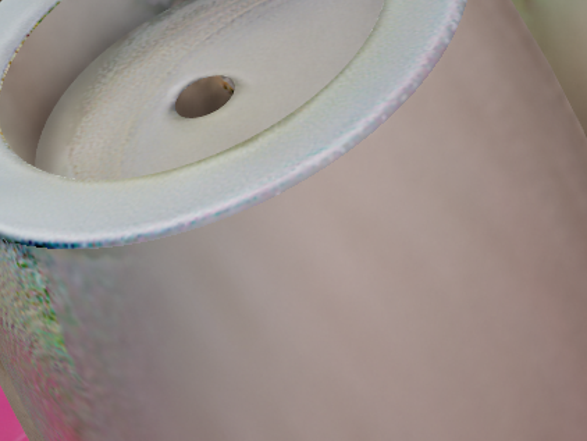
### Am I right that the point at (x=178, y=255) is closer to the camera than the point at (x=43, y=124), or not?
yep

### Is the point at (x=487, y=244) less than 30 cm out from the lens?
nope

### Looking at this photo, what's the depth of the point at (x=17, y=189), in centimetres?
40.5 cm

